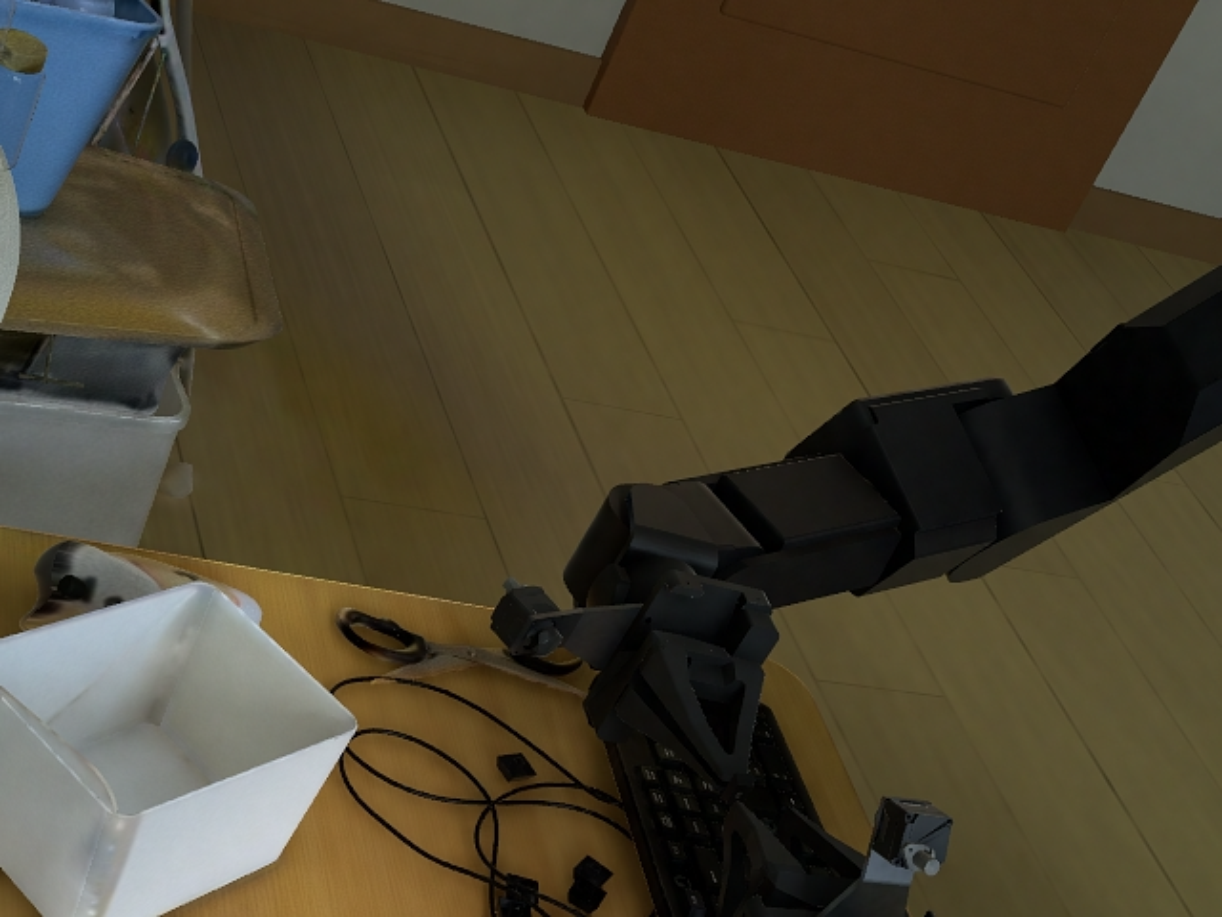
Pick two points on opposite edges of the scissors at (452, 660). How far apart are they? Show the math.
Actual size ~ 14.3 cm
Endpoints: (346, 637), (572, 686)
Apparent size = sqrt((572 - 346)**2 + (686 - 637)**2) = 231 px
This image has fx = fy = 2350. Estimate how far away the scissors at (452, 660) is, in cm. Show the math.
Distance = focal length * actual size / apparent size = 2350 * 14.3 / 231 = 145.5 cm
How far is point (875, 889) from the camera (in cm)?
105.1
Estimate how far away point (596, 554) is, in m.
1.29
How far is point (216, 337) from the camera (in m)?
1.87
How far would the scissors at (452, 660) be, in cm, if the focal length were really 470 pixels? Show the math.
Distance = focal length * actual size / apparent size = 470 * 14.3 / 231 = 29.1 cm
